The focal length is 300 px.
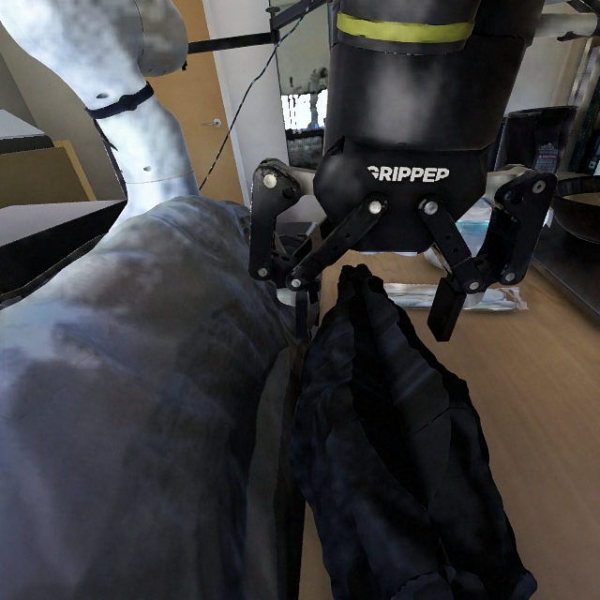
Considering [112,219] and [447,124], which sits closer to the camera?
[447,124]

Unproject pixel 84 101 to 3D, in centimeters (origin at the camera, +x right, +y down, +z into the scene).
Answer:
(-29.1, -26.9, 40.5)

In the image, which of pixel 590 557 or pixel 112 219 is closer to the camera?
pixel 590 557

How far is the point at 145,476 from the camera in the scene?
135 millimetres

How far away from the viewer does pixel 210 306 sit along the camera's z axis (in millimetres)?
228

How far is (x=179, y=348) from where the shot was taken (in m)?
0.190

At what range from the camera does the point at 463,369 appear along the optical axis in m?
0.283

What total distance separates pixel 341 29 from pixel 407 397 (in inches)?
5.48

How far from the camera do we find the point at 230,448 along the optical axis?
7.32 inches

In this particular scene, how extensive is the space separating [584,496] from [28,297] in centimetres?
35.6

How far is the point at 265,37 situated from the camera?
0.832 metres

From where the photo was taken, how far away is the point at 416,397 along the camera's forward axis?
13.9cm

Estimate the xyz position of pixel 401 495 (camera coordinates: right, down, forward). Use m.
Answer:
(0.038, 0.073, 0.111)

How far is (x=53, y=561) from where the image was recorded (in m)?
0.098

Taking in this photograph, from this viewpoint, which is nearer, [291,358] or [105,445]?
[105,445]

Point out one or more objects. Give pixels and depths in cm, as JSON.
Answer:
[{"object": "black cloth", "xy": [404, 527], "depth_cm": 10.3}]

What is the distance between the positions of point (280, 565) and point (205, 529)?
77 millimetres

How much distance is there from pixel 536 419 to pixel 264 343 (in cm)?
22.6
